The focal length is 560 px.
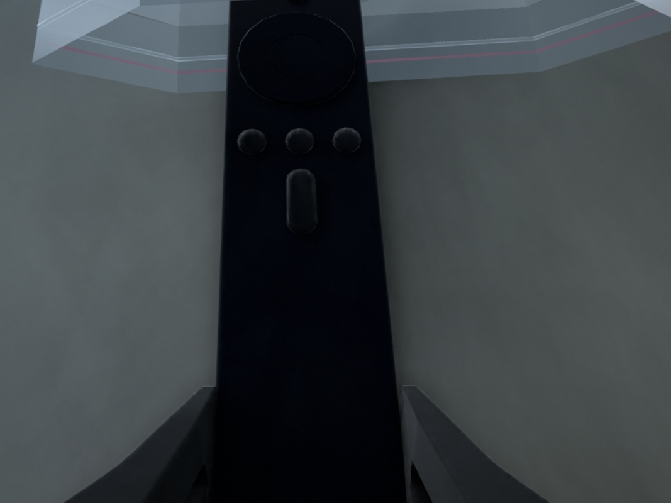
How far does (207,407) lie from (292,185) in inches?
2.11

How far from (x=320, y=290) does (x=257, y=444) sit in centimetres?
3.4

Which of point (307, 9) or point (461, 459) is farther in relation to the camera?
point (307, 9)

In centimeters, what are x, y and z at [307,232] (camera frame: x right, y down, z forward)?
(-0.6, -0.4, 12.7)

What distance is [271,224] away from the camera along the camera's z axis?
0.128 m

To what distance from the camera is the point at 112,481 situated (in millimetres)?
74

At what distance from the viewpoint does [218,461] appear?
0.354 feet

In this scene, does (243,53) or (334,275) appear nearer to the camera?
(334,275)

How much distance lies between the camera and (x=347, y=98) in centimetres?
14.3

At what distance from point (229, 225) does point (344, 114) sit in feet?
0.135

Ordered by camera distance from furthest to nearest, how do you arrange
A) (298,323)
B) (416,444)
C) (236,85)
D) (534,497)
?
(236,85)
(298,323)
(416,444)
(534,497)

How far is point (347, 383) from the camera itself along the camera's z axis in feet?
0.377

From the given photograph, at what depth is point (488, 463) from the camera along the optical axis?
8.0 cm

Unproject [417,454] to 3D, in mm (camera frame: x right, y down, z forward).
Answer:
(14, 34, 97)

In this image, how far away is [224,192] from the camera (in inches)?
5.13

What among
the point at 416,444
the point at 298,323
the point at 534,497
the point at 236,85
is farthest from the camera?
the point at 236,85

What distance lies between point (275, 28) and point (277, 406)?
0.098 metres

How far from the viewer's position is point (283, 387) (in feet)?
0.374

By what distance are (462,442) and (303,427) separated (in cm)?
3.6

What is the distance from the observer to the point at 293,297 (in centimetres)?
12.1

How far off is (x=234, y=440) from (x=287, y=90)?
0.275 ft

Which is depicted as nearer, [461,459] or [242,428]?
[461,459]

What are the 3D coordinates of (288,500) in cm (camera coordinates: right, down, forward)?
(-0.9, 4.6, 10.6)
